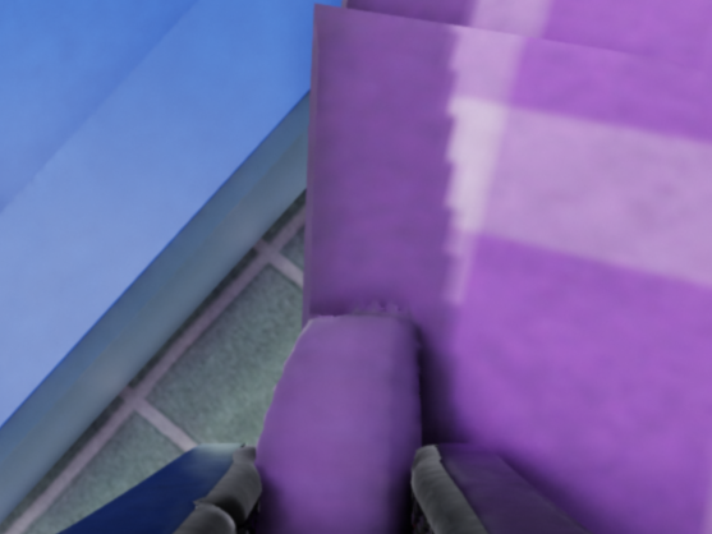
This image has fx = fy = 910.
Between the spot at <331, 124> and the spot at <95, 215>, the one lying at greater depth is the spot at <95, 215>.
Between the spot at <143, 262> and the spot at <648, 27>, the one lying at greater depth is the spot at <143, 262>.
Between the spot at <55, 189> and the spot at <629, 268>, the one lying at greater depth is the spot at <55, 189>.
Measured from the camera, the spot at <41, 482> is 18.2 centimetres away.
